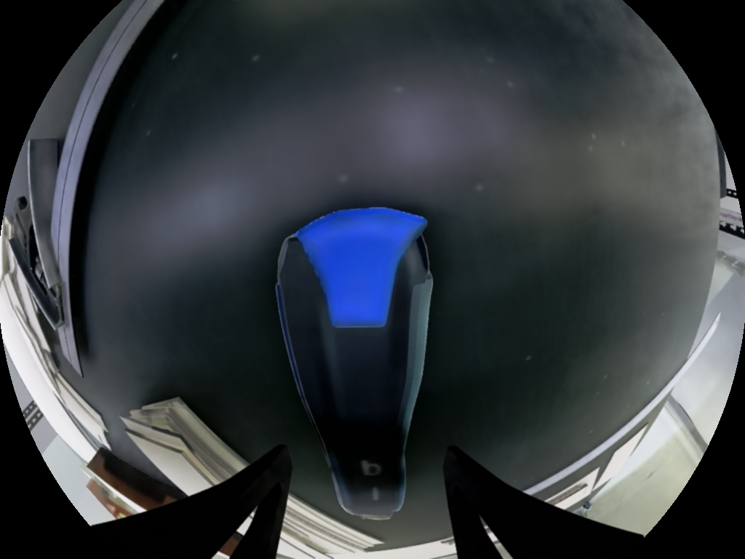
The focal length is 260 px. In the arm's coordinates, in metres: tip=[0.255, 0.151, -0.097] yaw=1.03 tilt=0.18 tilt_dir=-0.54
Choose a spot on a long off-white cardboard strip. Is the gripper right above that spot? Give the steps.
Long off-white cardboard strip: pixel (305, 504)
Going straight down, the gripper lands at: (367, 453)
Offset right in the picture ~ -0.044 m
Offset up in the picture ~ -0.098 m
Picture right, in the arm's axes = (cos(yaw), sin(yaw)) = (cos(1.03), sin(1.03)) = (0.515, 0.857)
Picture up, in the arm's axes = (-sin(yaw), cos(yaw)) = (-0.857, 0.515)
Move = offset right * picture right + offset up * picture up = -0.044 * (0.515, 0.857) + (-0.098) * (-0.857, 0.515) = (0.061, -0.088) m
New position = tip + move = (0.255, 0.151) + (0.061, -0.088) = (0.316, 0.063) m
Length of the move = sqrt(0.061**2 + (-0.088)**2) = 0.107 m
Lined up (within 0.02 m)? 0.107 >= 0.02, so no
